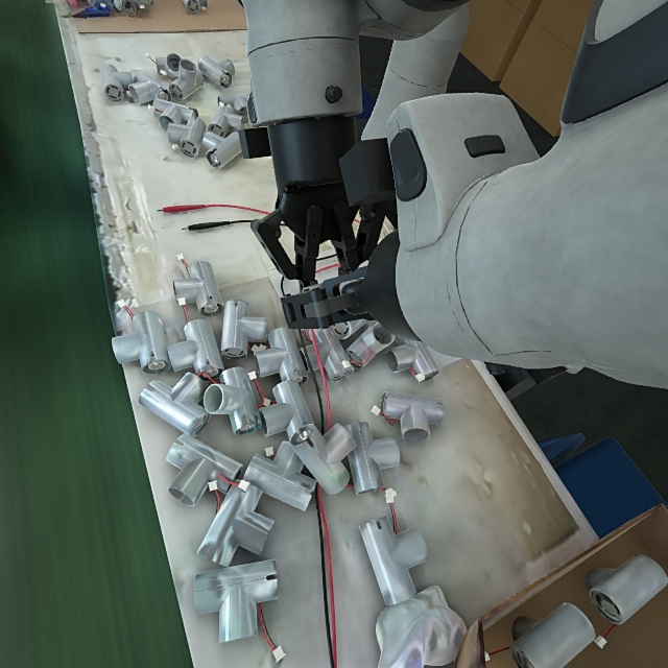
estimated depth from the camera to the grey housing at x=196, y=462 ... 388 millimeters
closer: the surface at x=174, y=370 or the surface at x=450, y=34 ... the surface at x=174, y=370
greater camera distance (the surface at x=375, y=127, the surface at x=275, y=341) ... the surface at x=375, y=127
